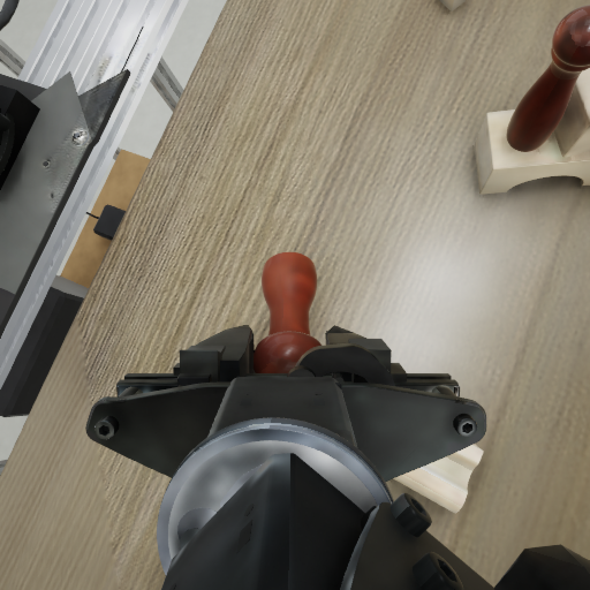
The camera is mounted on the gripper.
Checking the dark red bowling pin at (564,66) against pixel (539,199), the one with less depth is the dark red bowling pin at (564,66).
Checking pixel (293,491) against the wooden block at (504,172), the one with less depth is pixel (293,491).
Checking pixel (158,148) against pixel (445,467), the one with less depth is pixel (445,467).
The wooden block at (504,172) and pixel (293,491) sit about 0.204 m from each other.
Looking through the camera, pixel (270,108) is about 0.277 m away.
